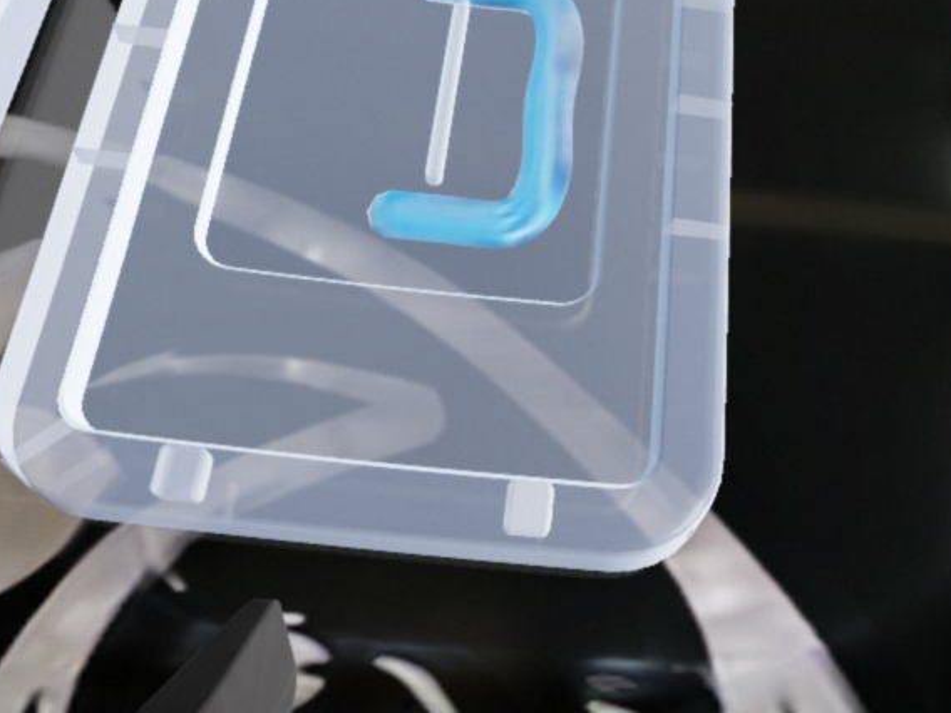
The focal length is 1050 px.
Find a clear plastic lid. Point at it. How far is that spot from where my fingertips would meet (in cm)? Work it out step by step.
Where the fingertips would meet: at (731, 635), depth ≈ 11.8 cm
Clear plastic lid: at (350, 330), depth ≈ 29.6 cm
Forward = object depth - fingertip depth = 29.6 - 11.8 = 17.8 cm
Right of the fingertips ≈ -9.0 cm
Down from the fingertips ≈ -1.7 cm
Total distance = sqrt(forward^2 + right^2 + down^2) = sqrt(17.8^2 + (-9.0)^2 + (-1.7)^2) = 20.0 cm
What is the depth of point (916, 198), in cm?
35.4
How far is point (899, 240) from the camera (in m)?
0.346
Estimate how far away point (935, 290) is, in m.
0.340
